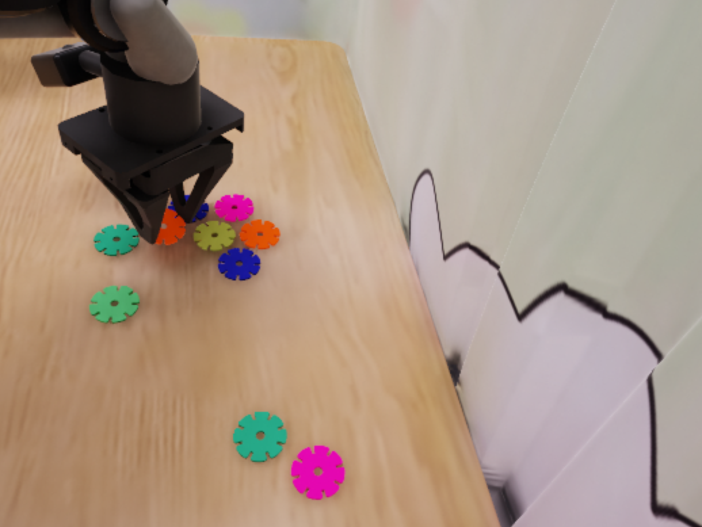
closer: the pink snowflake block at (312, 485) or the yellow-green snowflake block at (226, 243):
pink snowflake block
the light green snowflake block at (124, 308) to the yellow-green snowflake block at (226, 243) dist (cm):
9.4
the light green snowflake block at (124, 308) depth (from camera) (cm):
43.0
